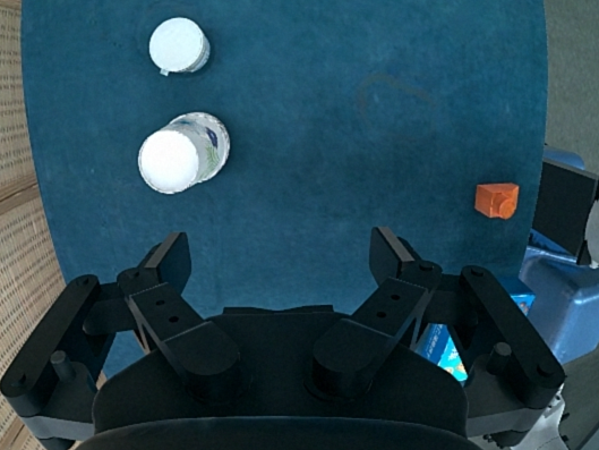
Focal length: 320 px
Could you check which is nearer to the camera, the orange block at x=495, y=200 or the spot at pixel x=134, y=6? -> the spot at pixel x=134, y=6
Distance of the spot at pixel x=225, y=37 from the lens? -> 29.4 centimeters
the spot at pixel x=211, y=68 further than 71 centimeters from cam -> no
Which lies at the greater depth: the spot at pixel x=541, y=218 or the spot at pixel x=60, y=303? -> the spot at pixel x=541, y=218
How much distance separates the camera from the spot at pixel x=339, y=79? -> 31.8 centimeters
Is the spot at pixel x=434, y=155 less than 10 centimeters away from where the picture was taken? -> no
Measure the orange block at x=495, y=200 to the spot at pixel x=225, y=37, straight line. -> 35.4 centimeters
The spot at pixel x=60, y=303 from the spot at pixel x=211, y=68, distance? -> 29.4 centimeters
